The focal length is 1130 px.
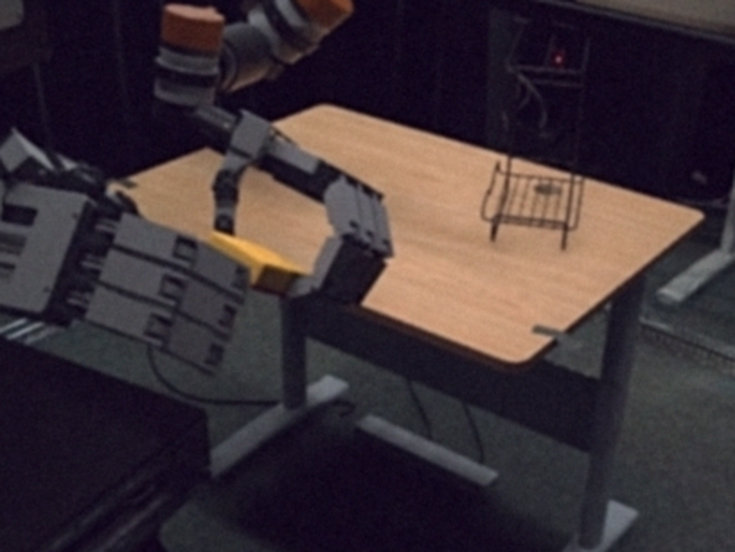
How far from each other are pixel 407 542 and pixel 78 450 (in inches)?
26.60

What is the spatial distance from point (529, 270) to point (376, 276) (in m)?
0.441

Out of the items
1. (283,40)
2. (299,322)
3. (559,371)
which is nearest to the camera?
(283,40)

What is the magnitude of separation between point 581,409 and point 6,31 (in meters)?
1.069

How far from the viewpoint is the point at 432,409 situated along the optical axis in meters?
2.409

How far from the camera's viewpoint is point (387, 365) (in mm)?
2130

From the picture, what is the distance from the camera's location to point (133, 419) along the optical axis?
1.685 metres

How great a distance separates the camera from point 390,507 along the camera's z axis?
2.112m

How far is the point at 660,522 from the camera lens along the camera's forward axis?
6.858 ft

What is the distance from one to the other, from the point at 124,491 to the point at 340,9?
2.366 ft

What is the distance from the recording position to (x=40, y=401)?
1.724m

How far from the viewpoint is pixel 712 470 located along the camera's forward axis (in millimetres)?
2238

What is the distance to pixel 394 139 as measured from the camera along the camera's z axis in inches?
80.48

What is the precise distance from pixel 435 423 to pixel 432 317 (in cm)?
93.5

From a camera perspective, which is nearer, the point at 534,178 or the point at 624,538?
the point at 534,178

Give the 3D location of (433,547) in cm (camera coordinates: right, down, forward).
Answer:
(12.0, 49.1, 201.6)

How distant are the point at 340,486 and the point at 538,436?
1.464 ft

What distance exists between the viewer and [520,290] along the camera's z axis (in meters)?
1.537

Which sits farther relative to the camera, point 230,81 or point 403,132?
point 403,132

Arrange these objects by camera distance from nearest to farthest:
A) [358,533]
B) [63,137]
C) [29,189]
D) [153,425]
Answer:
[29,189] → [153,425] → [358,533] → [63,137]

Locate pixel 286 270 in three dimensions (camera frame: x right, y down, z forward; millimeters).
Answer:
(-81, -5, 1135)

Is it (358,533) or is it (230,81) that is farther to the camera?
(358,533)

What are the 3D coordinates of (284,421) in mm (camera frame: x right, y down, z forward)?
(-167, 295, 2282)
